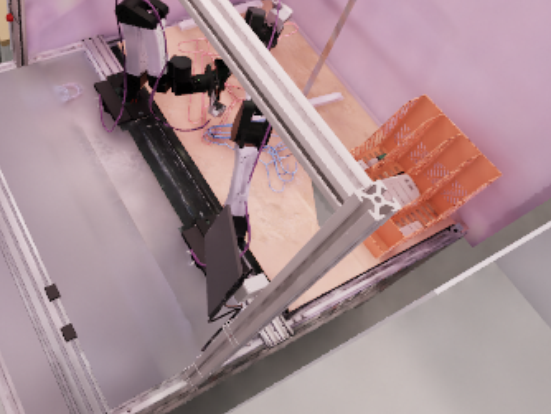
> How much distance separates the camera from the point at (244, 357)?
2.11 metres
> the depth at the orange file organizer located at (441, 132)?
1.89 metres
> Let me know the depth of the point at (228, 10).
0.76 metres
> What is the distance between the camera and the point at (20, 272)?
1.43 metres
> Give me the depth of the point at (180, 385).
1.46 metres
